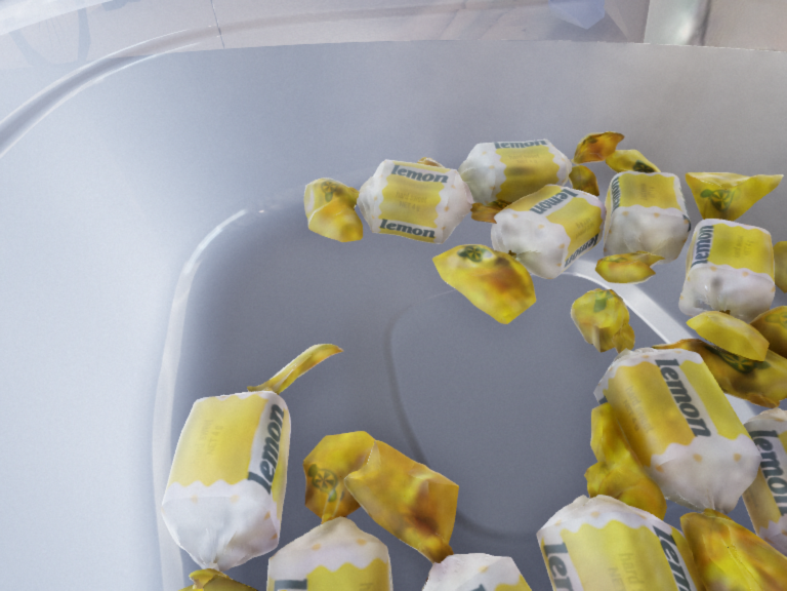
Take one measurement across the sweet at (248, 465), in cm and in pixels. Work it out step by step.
True size: about 1.5 cm
Opposite edges: (178, 441), (286, 478)
Size in the image = sqrt((286 - 178)^2 + (478 - 441)^2) = 114 px
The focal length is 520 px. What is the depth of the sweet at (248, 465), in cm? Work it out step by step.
Distance = focal length * true size / size in the image = 520 * 1.5 / 114 = 6.8 cm
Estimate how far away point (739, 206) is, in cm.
11.0
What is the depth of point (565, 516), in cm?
6.6
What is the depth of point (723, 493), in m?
0.070
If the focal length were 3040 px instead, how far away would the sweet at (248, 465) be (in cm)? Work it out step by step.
Distance = focal length * true size / size in the image = 3040 * 1.5 / 114 = 40.0 cm
